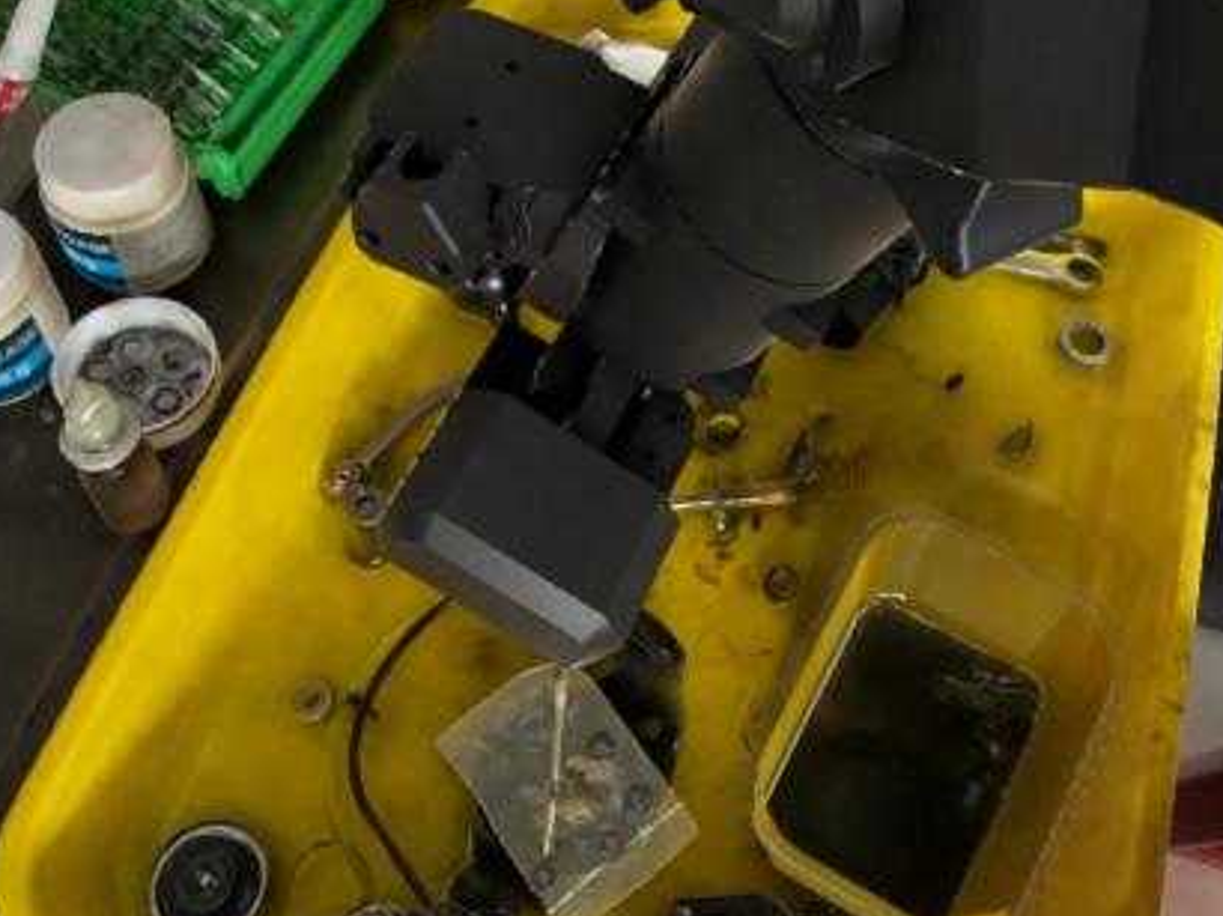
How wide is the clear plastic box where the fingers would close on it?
82mm

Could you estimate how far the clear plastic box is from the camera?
411mm

